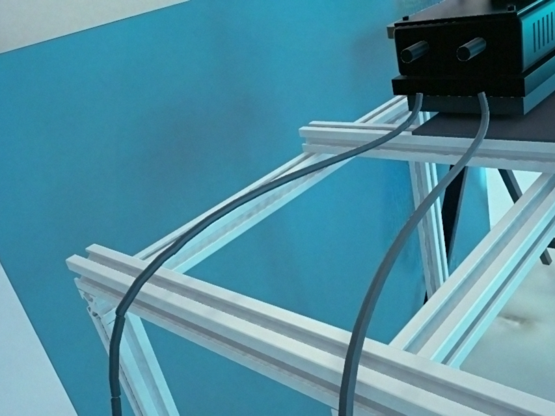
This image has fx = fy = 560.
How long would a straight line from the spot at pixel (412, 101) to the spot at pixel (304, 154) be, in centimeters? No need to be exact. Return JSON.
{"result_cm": 10}
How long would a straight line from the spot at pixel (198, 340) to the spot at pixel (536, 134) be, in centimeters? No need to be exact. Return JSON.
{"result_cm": 23}
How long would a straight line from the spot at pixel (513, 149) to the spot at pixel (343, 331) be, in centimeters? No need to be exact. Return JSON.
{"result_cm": 19}
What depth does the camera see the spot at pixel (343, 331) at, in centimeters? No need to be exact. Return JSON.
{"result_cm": 21}
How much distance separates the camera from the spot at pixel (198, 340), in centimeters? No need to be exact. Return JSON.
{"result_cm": 25}
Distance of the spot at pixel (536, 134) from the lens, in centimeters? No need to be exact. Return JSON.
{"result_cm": 33}
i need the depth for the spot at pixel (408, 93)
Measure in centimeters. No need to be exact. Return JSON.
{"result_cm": 39}
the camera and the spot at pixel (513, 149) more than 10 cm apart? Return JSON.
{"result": true}
